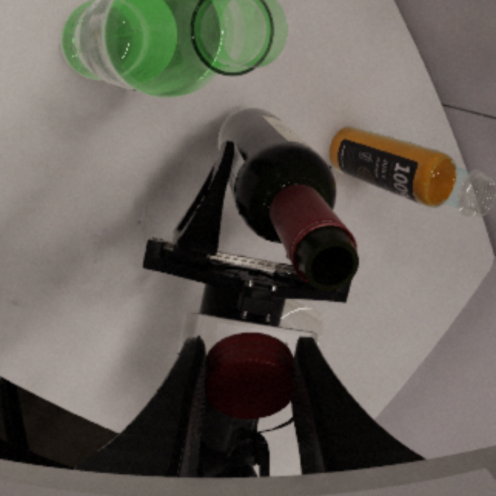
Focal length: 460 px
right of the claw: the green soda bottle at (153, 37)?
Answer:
no
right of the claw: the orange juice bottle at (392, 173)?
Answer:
yes
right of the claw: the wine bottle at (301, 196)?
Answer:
yes
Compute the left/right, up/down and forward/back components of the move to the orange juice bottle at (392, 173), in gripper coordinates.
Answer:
right by 13.9 cm, down by 3.5 cm and forward by 27.6 cm
